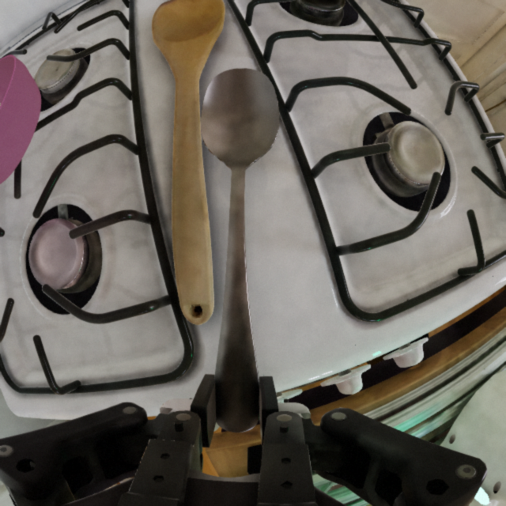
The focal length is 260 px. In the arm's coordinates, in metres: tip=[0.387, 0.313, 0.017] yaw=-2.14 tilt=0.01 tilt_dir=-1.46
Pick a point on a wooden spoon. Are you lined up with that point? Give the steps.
Wooden spoon: pixel (185, 45)
Going straight down, the gripper lands at: (241, 363)
Offset right in the picture ≈ -0.049 m
Offset up in the picture ≈ 0.245 m
Picture right, in the arm's axes = (cos(yaw), sin(yaw)) = (cos(-2.14), sin(-2.14)) = (-0.539, -0.842)
Picture up, in the arm's axes = (-sin(yaw), cos(yaw)) = (0.842, -0.539)
Move = offset right × picture right + offset up × picture up = -0.049 × (-0.539, -0.842) + 0.245 × (0.842, -0.539) = (0.233, -0.091) m
Goal = tip + move = (0.387, 0.313) + (0.233, -0.091) = (0.620, 0.222) m
Distance to move = √(0.233² + (-0.091)²) = 0.250 m
Lined up (within 0.02 m)? 0.250 ≥ 0.02, so no
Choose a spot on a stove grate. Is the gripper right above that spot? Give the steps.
Stove grate: pixel (466, 272)
Going straight down, the gripper lands at: (241, 363)
Offset right in the picture ≈ 0.182 m
Offset up in the picture ≈ 0.059 m
Picture right, in the arm's axes = (cos(yaw), sin(yaw)) = (cos(-2.14), sin(-2.14)) = (-0.539, -0.842)
Picture up, in the arm's axes = (-sin(yaw), cos(yaw)) = (0.842, -0.539)
Move = offset right × picture right + offset up × picture up = 0.182 × (-0.539, -0.842) + 0.059 × (0.842, -0.539) = (-0.048, -0.185) m
Goal = tip + move = (0.387, 0.313) + (-0.048, -0.185) = (0.339, 0.128) m
Distance to move = √((-0.048)² + (-0.185)²) = 0.191 m
Lined up (within 0.02 m)? 0.191 ≥ 0.02, so no
